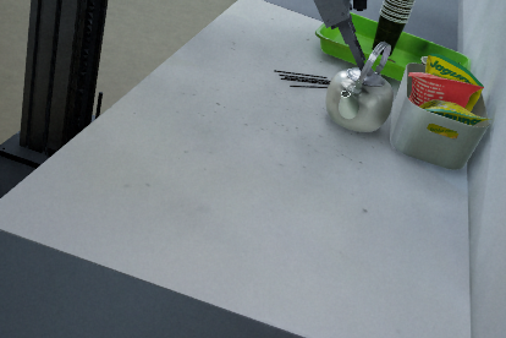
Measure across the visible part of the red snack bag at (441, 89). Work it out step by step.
Real span ≈ 12.0 cm
Edges: (412, 89), (476, 90)
Apparent span = √((476 - 412)² + (90 - 89)²) = 64 px
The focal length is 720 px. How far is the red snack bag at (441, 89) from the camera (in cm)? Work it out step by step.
Depth = focal length · real span / apparent span = 720 · 12.0 / 64 = 135.0 cm
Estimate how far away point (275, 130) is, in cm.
124.2
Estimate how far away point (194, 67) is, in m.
1.362
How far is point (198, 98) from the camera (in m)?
1.256
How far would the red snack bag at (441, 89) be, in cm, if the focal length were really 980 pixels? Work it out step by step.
Depth = focal length · real span / apparent span = 980 · 12.0 / 64 = 183.8 cm
